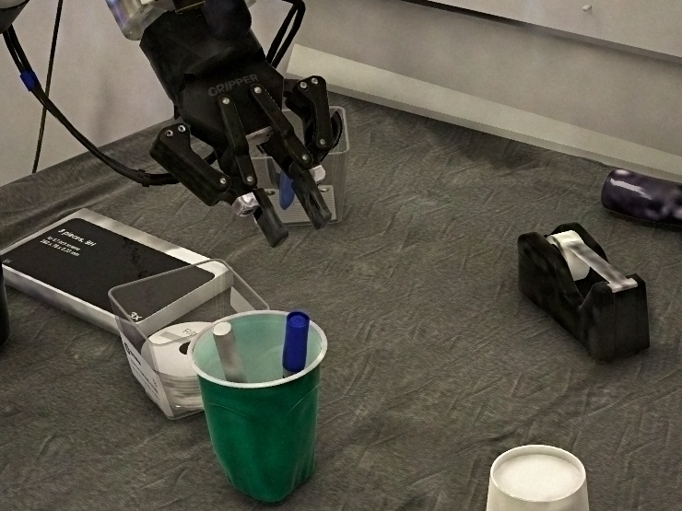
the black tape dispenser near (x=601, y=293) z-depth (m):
1.44
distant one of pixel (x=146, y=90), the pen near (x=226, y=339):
pixel (x=146, y=90)
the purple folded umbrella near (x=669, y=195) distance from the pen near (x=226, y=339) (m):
0.57
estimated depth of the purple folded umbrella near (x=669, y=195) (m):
1.64
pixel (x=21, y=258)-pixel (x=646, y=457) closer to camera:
pixel (x=646, y=457)
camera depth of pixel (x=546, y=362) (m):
1.47
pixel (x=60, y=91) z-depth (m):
2.27
